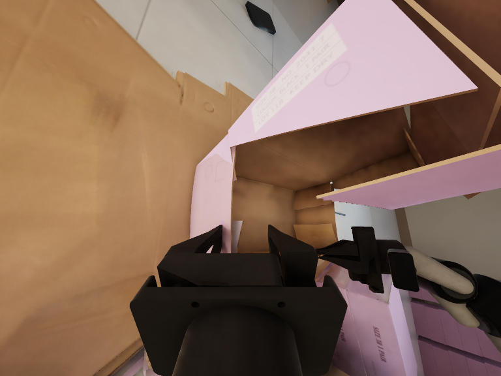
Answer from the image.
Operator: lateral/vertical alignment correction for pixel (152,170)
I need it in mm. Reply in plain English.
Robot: To face pixel (152,170) head-on, the hand should translate 129 millimeters left and 52 millimeters up.
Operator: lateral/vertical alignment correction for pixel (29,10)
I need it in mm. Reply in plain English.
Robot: To face pixel (29,10) head-on, the hand should translate 229 millimeters left and 223 millimeters up.
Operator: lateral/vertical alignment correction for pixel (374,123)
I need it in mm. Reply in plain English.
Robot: To face pixel (374,123) head-on, the hand should translate 174 millimeters right and 114 millimeters up.
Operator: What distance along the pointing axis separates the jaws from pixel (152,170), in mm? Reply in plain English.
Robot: The remaining forward travel before the fingers are even with pixel (152,170) is 64 millimeters.
